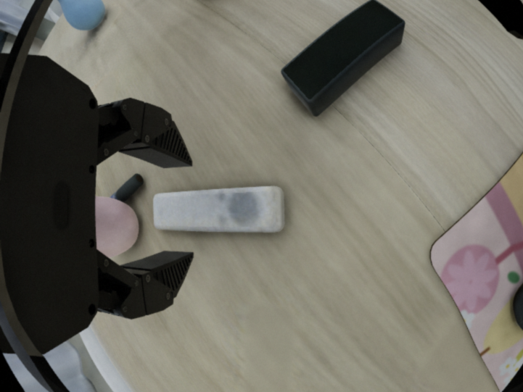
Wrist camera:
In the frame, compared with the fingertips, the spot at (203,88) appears higher.
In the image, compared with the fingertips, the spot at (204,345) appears lower.
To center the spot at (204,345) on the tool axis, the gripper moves 0.2 centimeters to the left and 15.3 centimeters down.
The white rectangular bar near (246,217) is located 5.6 centimeters from the end effector's fingertips.
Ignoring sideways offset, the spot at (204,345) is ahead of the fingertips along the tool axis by 4.6 centimeters.
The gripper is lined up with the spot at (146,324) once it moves 9.2 centimeters to the left and 15.2 centimeters down.
